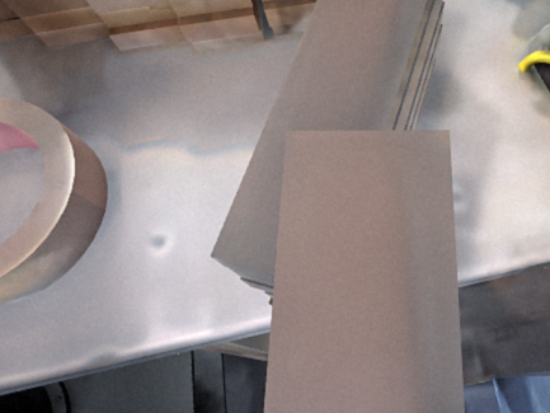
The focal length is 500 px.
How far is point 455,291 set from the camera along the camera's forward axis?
4.56 inches

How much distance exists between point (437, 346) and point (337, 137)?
6.0cm

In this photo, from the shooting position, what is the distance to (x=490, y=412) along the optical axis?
0.216 m

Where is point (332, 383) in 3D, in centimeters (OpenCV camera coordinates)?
(1.5, 4.0, 11.6)

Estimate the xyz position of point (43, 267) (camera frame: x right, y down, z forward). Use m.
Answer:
(-0.112, 0.031, 0.295)

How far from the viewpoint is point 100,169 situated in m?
0.324

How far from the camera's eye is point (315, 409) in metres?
0.115

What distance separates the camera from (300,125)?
0.634 ft

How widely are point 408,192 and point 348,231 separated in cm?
1.9

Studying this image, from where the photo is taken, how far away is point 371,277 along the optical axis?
4.79 inches

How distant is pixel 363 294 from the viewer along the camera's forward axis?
4.76 inches

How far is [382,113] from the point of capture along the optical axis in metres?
0.187

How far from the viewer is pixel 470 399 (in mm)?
219

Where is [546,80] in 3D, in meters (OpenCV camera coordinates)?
(0.172, -0.079, 0.283)
